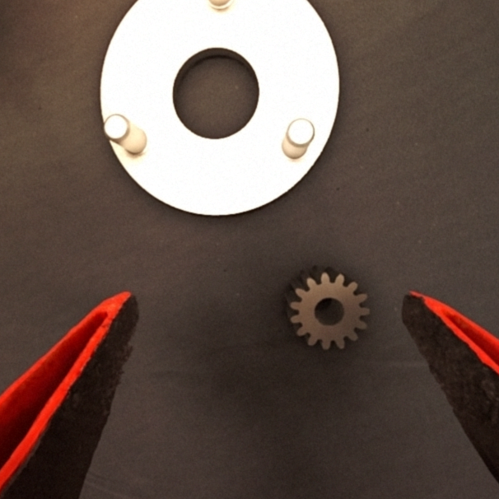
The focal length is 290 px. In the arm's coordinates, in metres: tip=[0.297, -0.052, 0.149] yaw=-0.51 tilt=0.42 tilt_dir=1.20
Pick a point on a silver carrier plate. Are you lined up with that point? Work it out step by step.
Silver carrier plate: pixel (179, 34)
Spot straight below the gripper: (262, 267)
Gap right in the picture ≈ -0.048 m
Gap up in the picture ≈ 0.133 m
Picture right, in the arm's axes = (cos(yaw), sin(yaw)) = (cos(-0.51), sin(-0.51)) = (0.873, -0.488)
Picture up, in the arm's axes = (-sin(yaw), cos(yaw)) = (0.488, 0.873)
Move = gap right × picture right + gap up × picture up = -0.048 × (0.873, -0.488) + 0.133 × (0.488, 0.873) = (0.023, 0.140) m
New position = tip + move = (0.297, -0.052) + (0.023, 0.140) = (0.320, 0.088) m
Length of the move = √(0.023² + 0.140²) = 0.142 m
Lined up (within 0.02 m)? 0.142 ≥ 0.02, so no
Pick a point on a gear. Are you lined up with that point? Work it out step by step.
Gear: pixel (344, 286)
Spot straight below the gripper: (262, 267)
Gap right in the picture ≈ 0.042 m
Gap up in the picture ≈ -0.006 m
Picture right, in the arm's axes = (cos(yaw), sin(yaw)) = (cos(-0.51), sin(-0.51)) = (0.873, -0.488)
Picture up, in the arm's axes = (-sin(yaw), cos(yaw)) = (0.488, 0.873)
Move = gap right × picture right + gap up × picture up = 0.042 × (0.873, -0.488) + (-0.006) × (0.488, 0.873) = (0.034, -0.026) m
New position = tip + move = (0.297, -0.052) + (0.034, -0.026) = (0.331, -0.078) m
Length of the move = √(0.034² + (-0.026)²) = 0.043 m
Lined up (within 0.02 m)? 0.043 ≥ 0.02, so no
